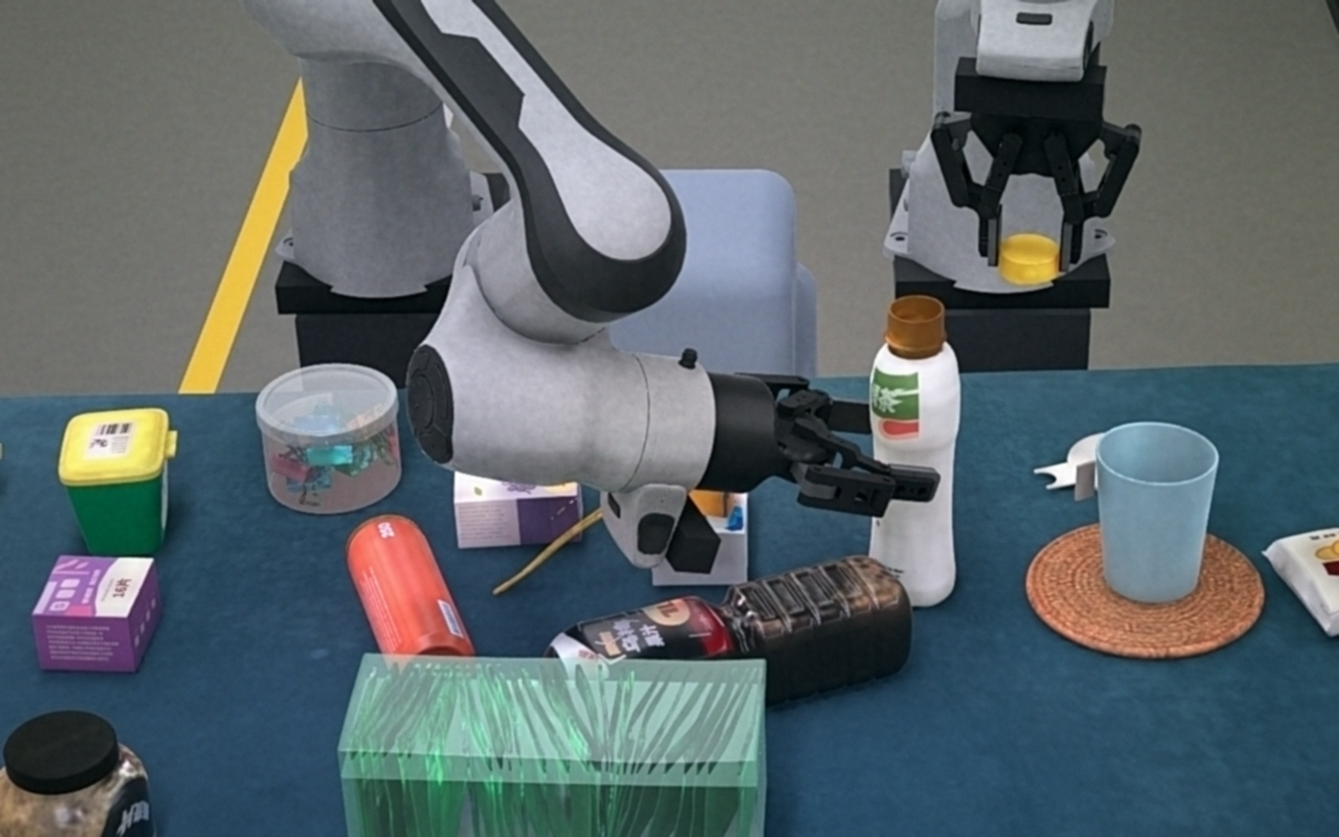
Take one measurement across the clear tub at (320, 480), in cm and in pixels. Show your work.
Physical size ≈ 9.6 cm
Edges: (266, 476), (400, 460)
Size in pixels = sqrt((400 - 266)^2 + (476 - 460)^2) = 135 px
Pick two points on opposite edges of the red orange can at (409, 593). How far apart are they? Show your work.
Physical size ≈ 5.4 cm
Edges: (366, 612), (442, 579)
Size in pixels = sqrt((442 - 366)^2 + (612 - 579)^2) = 83 px
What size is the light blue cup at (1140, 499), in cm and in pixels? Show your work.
Physical size ≈ 11.7 cm
Edges: (1124, 596), (1154, 422)
Size in pixels = sqrt((1154 - 1124)^2 + (596 - 422)^2) = 177 px
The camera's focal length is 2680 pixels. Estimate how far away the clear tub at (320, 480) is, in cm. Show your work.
Distance = focal length * physical size / size in pixels = 2680 * 9.6 / 135 = 190.6 cm
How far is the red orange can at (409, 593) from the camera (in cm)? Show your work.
Distance = focal length * physical size / size in pixels = 2680 * 5.4 / 83 = 174.4 cm
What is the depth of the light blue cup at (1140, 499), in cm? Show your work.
Distance = focal length * physical size / size in pixels = 2680 * 11.7 / 177 = 177.2 cm
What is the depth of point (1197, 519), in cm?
174.5
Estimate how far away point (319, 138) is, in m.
2.118
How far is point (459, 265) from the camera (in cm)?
165.1
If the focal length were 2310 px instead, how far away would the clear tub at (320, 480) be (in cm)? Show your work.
Distance = focal length * physical size / size in pixels = 2310 * 9.6 / 135 = 164.3 cm
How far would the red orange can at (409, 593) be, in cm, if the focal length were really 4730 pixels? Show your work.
Distance = focal length * physical size / size in pixels = 4730 * 5.4 / 83 = 307.7 cm
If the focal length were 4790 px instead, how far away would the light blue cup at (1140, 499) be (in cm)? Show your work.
Distance = focal length * physical size / size in pixels = 4790 * 11.7 / 177 = 316.6 cm
